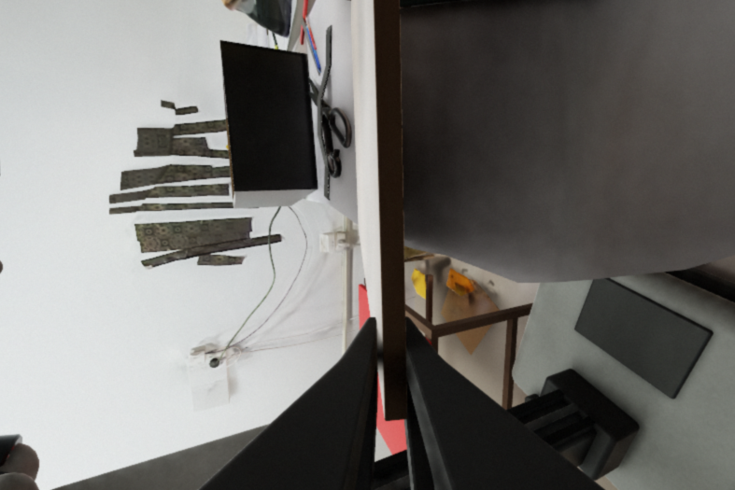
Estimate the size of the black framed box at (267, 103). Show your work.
Physical span ≈ 35.8 cm
Edge pixels: (263, 46), (276, 207)
Span in pixels = √((276 - 263)² + (207 - 46)²) = 162 px
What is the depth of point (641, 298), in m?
0.611
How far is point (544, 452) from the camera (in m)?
0.046
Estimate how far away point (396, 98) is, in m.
0.076
